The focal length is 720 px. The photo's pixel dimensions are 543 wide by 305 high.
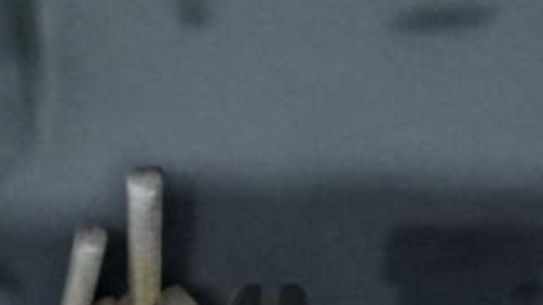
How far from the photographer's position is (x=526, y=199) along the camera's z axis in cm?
11.7

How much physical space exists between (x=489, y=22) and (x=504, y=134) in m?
0.020

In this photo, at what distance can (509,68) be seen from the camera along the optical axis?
0.101 meters

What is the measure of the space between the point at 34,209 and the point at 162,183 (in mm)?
24

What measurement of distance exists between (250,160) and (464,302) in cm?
5.2

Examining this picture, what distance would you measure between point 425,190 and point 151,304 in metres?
0.051

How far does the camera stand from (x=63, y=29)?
0.099 meters

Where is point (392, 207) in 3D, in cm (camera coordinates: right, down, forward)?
(2.0, 0.9, 11.9)

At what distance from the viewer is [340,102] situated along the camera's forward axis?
10.6 cm

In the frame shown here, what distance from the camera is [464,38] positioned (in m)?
0.098

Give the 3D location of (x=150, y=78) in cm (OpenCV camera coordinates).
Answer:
(-1.7, -1.1, 10.4)

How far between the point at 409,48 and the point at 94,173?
5.3 centimetres

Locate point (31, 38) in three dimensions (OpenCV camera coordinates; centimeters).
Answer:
(-3.3, -1.6, 10.0)

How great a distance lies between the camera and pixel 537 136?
10.9cm

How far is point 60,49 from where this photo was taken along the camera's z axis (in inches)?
3.99

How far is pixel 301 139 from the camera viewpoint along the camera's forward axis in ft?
0.363

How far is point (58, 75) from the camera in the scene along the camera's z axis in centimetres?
10.4
